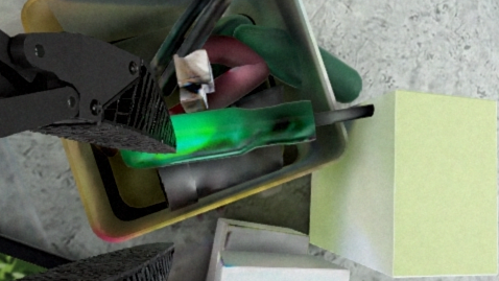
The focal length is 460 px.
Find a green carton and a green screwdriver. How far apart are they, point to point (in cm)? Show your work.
Green carton: at (381, 216), depth ≈ 23.0 cm
Green screwdriver: at (268, 123), depth ≈ 23.7 cm
Difference across the image ≈ 7.3 cm
Depth difference = 23.7 − 23.0 = 0.7 cm
Total distance = √(difference across the image² + depth difference²) = √(7.3² + 0.7²) = 7.3 cm
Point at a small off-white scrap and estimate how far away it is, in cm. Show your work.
Location: (189, 83)
Edge pixels: (178, 83), (212, 78)
Apparent span = √((212 − 178)² + (83 − 78)²) = 34 px
Physical span ≈ 1.8 cm
Distance = focal length × physical span ÷ apparent span = 460 × 1.8 ÷ 34 = 24.4 cm
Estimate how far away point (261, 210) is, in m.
0.33
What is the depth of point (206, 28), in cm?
26.0
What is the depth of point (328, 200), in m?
0.30
